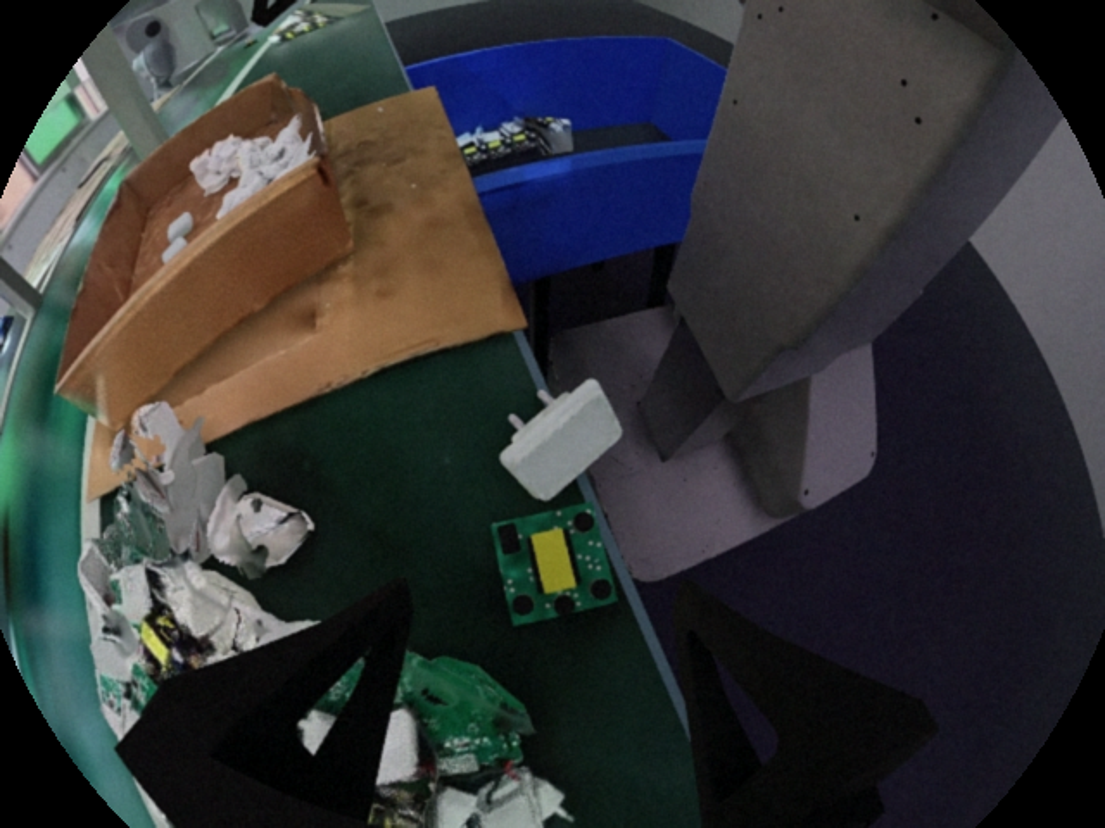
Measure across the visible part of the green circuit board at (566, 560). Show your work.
Physical size ≈ 4.6 cm
Endpoints: (501, 576), (605, 552)
Size in pixels = √((605 − 501)² + (576 − 552)²) = 107 px
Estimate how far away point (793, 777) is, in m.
0.038
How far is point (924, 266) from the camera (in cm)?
20.2
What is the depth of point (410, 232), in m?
0.243
